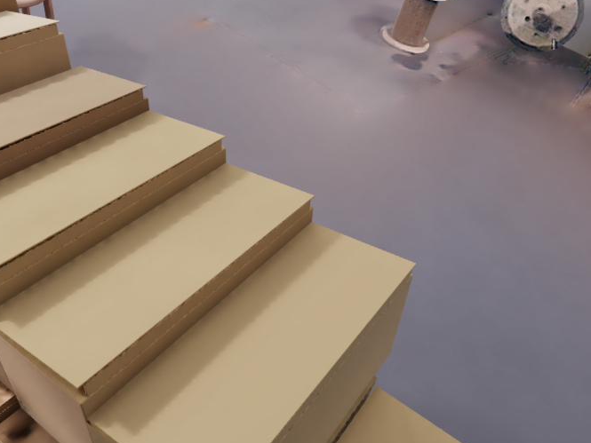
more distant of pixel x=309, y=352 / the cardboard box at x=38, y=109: The cardboard box at x=38, y=109
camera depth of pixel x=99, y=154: 0.42 m
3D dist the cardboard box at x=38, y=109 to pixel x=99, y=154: 0.07 m
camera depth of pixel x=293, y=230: 0.41 m
